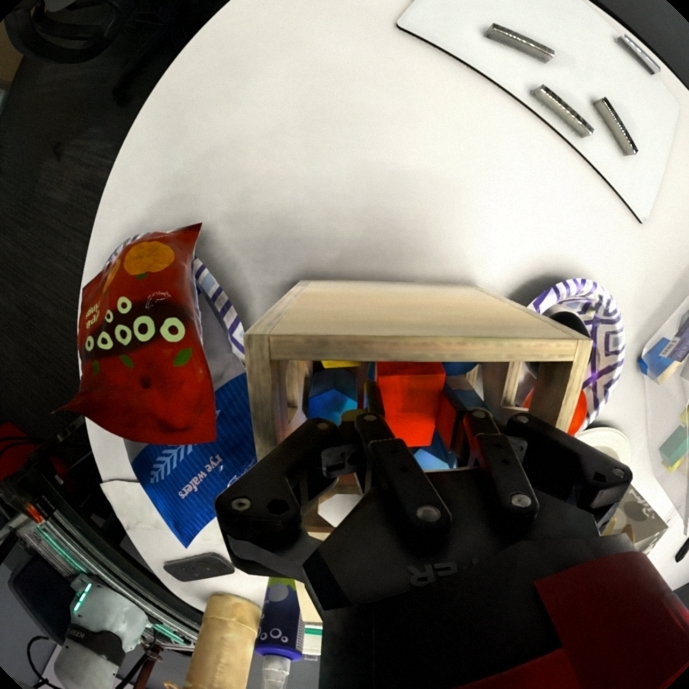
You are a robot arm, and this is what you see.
Could you check which is nearer to the camera, the metal bar at column 559, row 105 or the spot at pixel column 480, row 683? Answer in JSON.
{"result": "spot at pixel column 480, row 683"}

Distance from camera: which is greater, the spot at pixel column 282, row 511 or the red snack bag at column 144, row 345? Answer in JSON.
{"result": "red snack bag at column 144, row 345"}

The spot at pixel column 132, row 479 — depth? I need it in cm. Answer in JSON.
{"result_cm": 32.0}

Tell me the distance from the viewpoint to the spot at pixel column 182, row 60. I need it in cm. Answer in JSON.
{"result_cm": 17.9}

Say which is nearer to the lens: the spot at pixel column 278, row 415 or the spot at pixel column 294, row 211. Answer in JSON.
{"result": "spot at pixel column 278, row 415"}

Quick one: depth of the spot at pixel column 582, row 272? I need it in cm. Answer in JSON.
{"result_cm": 23.5}

